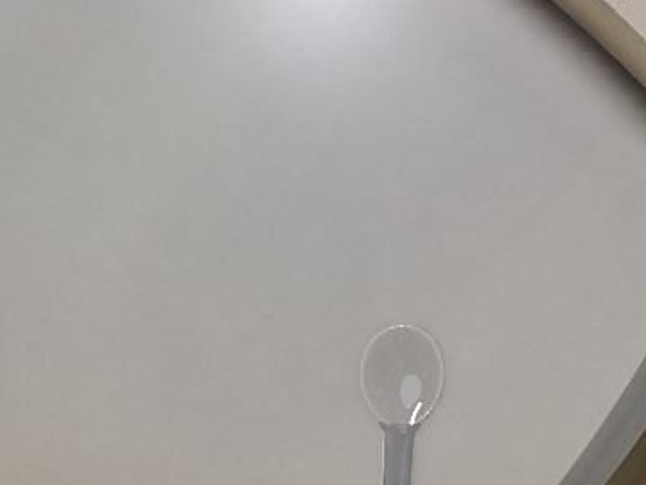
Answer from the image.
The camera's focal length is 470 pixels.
Looking through the camera, point x=490, y=394 is about 15.7 centimetres away.
In this image, the depth of the clear plastic spoon at pixel x=395, y=352 is roughly 15.8 centimetres.
The depth of point x=641, y=173 is 13.2 centimetres.
The distance from the camera to point x=288, y=135 is 15.0 centimetres.
Measured point to point, the clear plastic spoon at pixel x=395, y=352 and point x=641, y=173 are 10.7 centimetres apart.
distance from point x=454, y=396 to point x=490, y=394 is roughly 1.3 centimetres
From the lens, point x=259, y=2 is about 14.2 centimetres away.
The estimated depth of point x=101, y=193 from the camera is 16.5 centimetres.
